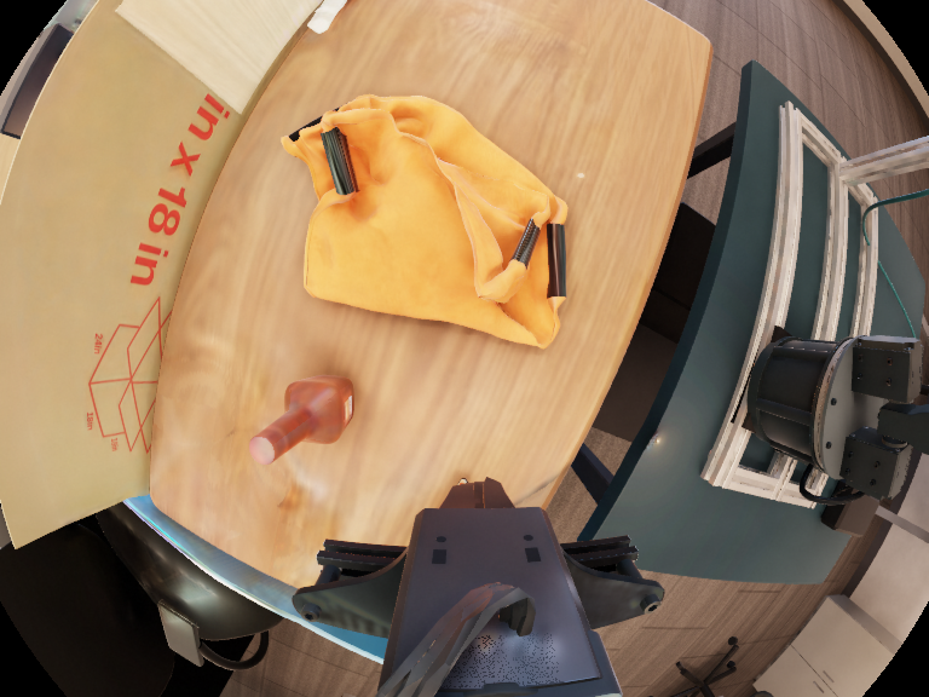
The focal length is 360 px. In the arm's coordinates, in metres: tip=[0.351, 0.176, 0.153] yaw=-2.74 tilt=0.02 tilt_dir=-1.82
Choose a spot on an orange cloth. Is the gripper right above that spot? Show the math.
Orange cloth: at (380, 238)
Spot straight below the gripper: (468, 424)
Offset right in the picture: about -0.055 m
Offset up in the picture: about 0.121 m
Picture right, in the arm's axes = (cos(yaw), sin(yaw)) = (cos(-2.74), sin(-2.74)) = (-0.920, -0.391)
Picture up, in the arm's axes = (-sin(yaw), cos(yaw)) = (0.391, -0.920)
Move = offset right * picture right + offset up * picture up = -0.055 * (-0.920, -0.391) + 0.121 * (0.391, -0.920) = (0.098, -0.090) m
New position = tip + move = (0.351, 0.176) + (0.098, -0.090) = (0.449, 0.086) m
Length of the move = sqrt(0.098^2 + (-0.090)^2) = 0.133 m
Lined up (within 0.02 m)? 0.133 >= 0.02, so no
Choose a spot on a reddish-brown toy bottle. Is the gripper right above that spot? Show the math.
Reddish-brown toy bottle: at (328, 397)
Spot straight below the gripper: (468, 424)
Offset right in the picture: about -0.080 m
Offset up in the picture: about 0.030 m
Picture right, in the arm's axes = (cos(yaw), sin(yaw)) = (cos(-2.74), sin(-2.74)) = (-0.920, -0.391)
Picture up, in the arm's axes = (-sin(yaw), cos(yaw)) = (0.391, -0.920)
Move = offset right * picture right + offset up * picture up = -0.080 * (-0.920, -0.391) + 0.030 * (0.391, -0.920) = (0.085, 0.004) m
New position = tip + move = (0.351, 0.176) + (0.085, 0.004) = (0.436, 0.180) m
Length of the move = sqrt(0.085^2 + 0.004^2) = 0.085 m
Lined up (within 0.02 m)? 0.085 >= 0.02, so no
